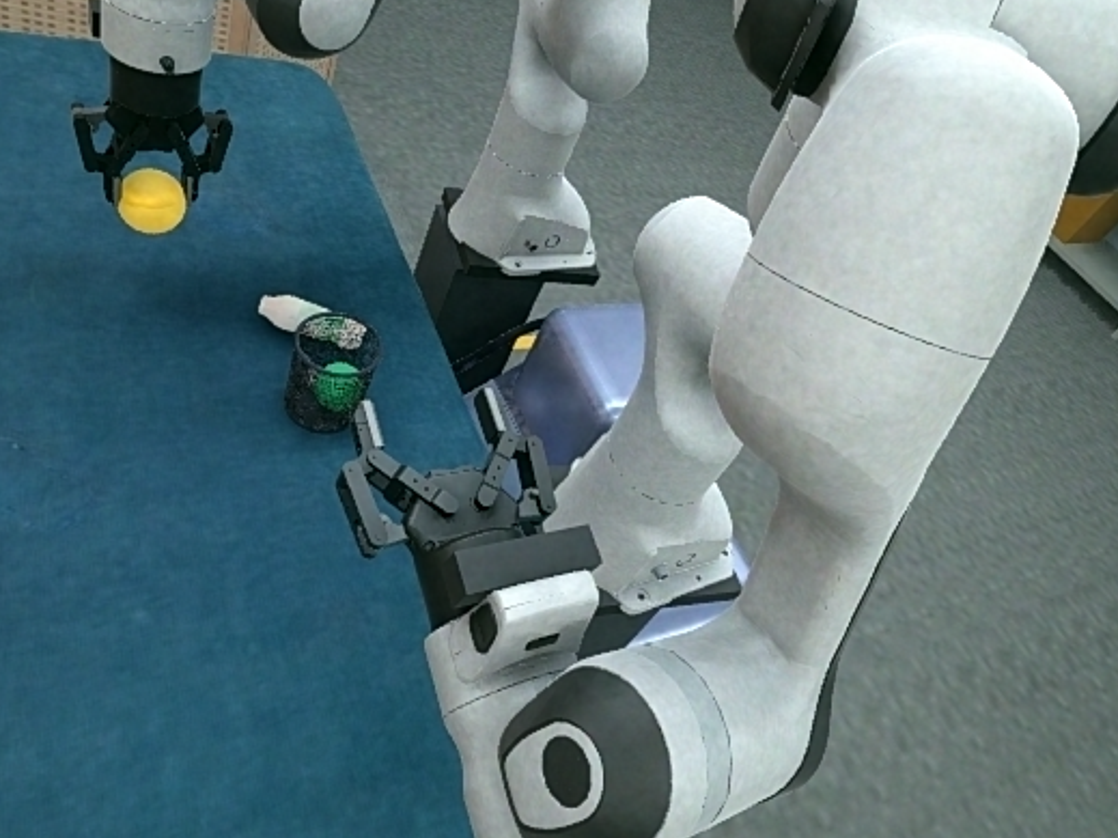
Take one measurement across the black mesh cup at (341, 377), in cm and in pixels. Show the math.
Physical span ~ 8.4 cm
Opposite edges: (293, 356), (368, 389)
Span in the image = sqrt((368 - 293)**2 + (389 - 356)**2) = 82 px
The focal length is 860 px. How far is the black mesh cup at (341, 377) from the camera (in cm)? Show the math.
Depth = focal length * physical span / span in the image = 860 * 8.4 / 82 = 88.1 cm
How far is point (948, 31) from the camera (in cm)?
36.2
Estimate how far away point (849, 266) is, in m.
0.326
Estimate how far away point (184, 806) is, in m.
0.636
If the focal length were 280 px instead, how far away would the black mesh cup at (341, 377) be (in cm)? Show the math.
Depth = focal length * physical span / span in the image = 280 * 8.4 / 82 = 28.7 cm
